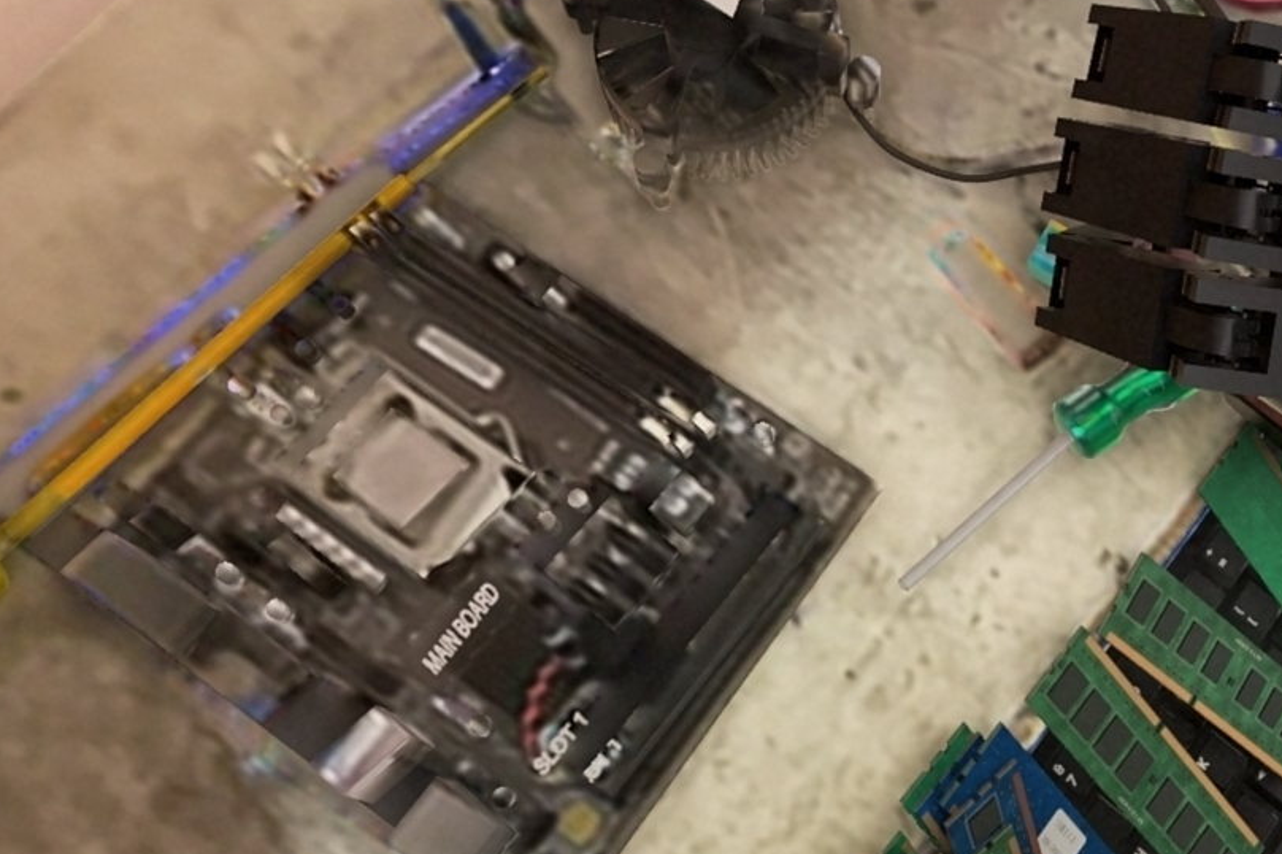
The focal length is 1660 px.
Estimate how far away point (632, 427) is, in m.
0.559
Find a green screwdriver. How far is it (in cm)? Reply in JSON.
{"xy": [1097, 410], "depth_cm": 54.0}
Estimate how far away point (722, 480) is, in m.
0.553
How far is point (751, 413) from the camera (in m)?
0.562
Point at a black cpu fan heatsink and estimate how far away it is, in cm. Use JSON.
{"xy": [751, 83], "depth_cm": 57.1}
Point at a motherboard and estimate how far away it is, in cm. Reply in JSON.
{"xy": [587, 500], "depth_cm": 54.6}
